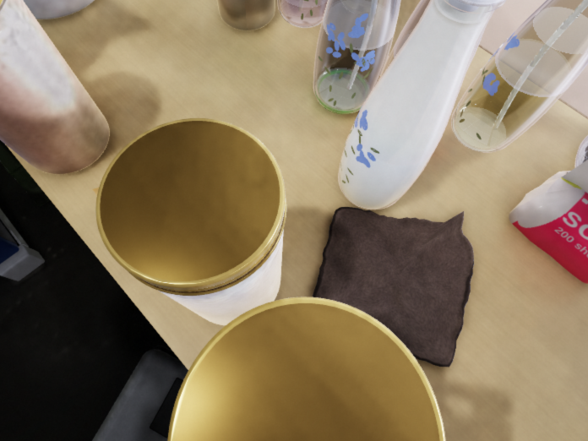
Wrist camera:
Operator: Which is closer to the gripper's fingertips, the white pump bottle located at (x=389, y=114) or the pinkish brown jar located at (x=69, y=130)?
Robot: the white pump bottle
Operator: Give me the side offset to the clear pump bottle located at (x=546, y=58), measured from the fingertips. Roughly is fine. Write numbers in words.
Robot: right twenty centimetres
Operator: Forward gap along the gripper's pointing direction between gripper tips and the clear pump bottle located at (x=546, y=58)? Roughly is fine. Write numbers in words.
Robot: seventeen centimetres
